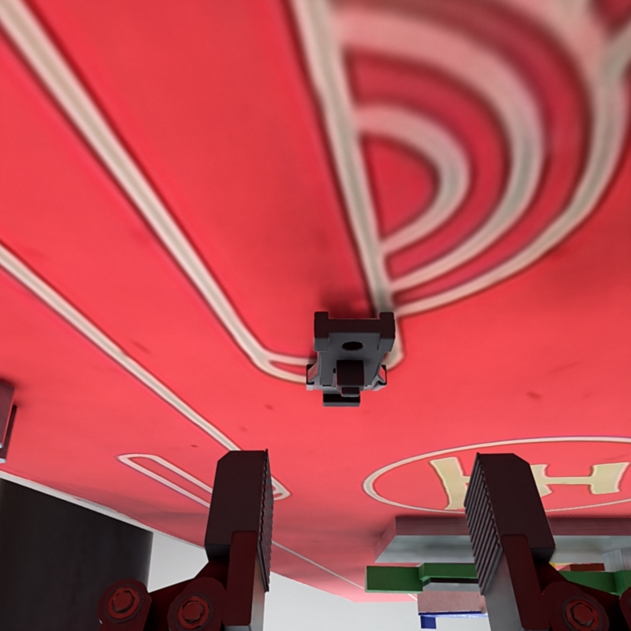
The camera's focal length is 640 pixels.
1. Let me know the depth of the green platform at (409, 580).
392 mm.
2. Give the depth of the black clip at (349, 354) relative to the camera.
135 mm.
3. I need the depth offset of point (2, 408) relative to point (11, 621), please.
-277 mm.
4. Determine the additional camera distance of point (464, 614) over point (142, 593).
611 mm.
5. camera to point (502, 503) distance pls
103 mm.
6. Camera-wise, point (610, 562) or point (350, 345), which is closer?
Point (350, 345).
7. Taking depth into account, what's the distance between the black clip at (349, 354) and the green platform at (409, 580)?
304 mm.
